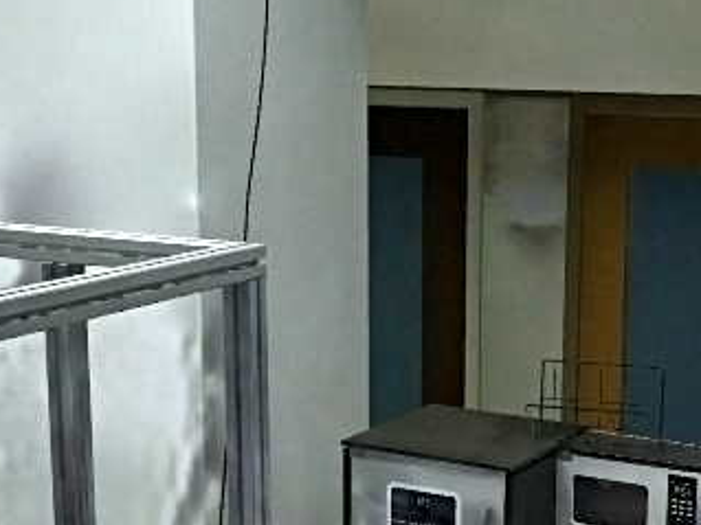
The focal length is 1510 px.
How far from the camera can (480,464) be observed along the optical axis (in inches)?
89.84

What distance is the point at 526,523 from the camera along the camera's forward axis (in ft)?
7.59

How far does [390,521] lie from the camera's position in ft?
7.85

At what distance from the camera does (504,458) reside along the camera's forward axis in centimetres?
230.7

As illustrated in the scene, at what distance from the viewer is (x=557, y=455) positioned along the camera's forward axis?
238.5 cm

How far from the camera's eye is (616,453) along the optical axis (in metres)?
2.34

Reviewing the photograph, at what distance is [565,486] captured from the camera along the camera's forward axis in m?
2.38

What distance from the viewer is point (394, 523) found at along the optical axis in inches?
94.08

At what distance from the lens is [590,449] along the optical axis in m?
2.36
